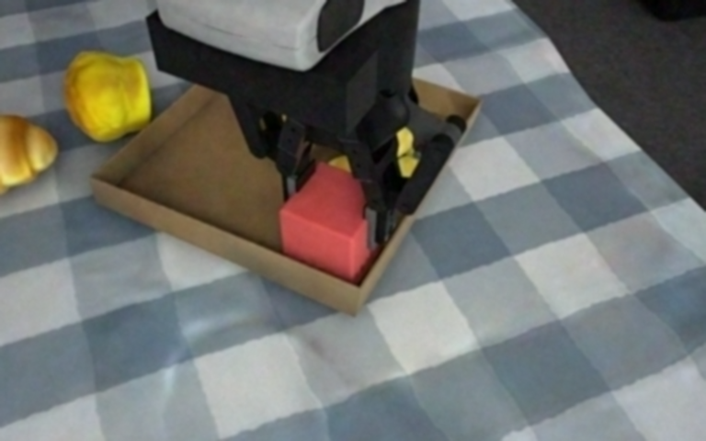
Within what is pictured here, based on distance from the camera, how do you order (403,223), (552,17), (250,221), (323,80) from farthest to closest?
1. (552,17)
2. (250,221)
3. (403,223)
4. (323,80)

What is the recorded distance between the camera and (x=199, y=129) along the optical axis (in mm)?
532

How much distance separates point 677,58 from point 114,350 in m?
1.865

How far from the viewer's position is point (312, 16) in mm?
234

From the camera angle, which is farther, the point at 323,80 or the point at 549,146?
the point at 549,146

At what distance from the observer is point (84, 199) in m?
0.485

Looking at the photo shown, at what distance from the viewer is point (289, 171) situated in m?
0.402

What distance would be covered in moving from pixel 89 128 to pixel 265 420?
25.6cm

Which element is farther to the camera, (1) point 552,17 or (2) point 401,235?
(1) point 552,17

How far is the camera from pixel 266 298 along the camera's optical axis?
0.429 meters

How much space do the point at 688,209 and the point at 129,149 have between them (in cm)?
39.5

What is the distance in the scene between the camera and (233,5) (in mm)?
238

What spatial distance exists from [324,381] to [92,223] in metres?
0.200

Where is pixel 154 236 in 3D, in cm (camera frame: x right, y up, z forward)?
(-13.2, -1.1, 46.3)

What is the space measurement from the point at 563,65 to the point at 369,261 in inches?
11.31

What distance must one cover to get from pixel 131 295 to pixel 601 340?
0.286 m

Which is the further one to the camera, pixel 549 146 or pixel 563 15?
pixel 563 15

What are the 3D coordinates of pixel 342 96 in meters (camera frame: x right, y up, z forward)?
(-0.004, 0.045, 0.251)

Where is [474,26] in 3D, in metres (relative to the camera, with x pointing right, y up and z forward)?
(0.112, 0.179, 0.640)

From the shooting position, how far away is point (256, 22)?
235 millimetres

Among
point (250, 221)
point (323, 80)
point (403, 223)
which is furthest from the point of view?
point (250, 221)

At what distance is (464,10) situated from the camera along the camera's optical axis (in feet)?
2.158

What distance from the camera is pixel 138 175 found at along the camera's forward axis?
1.630ft
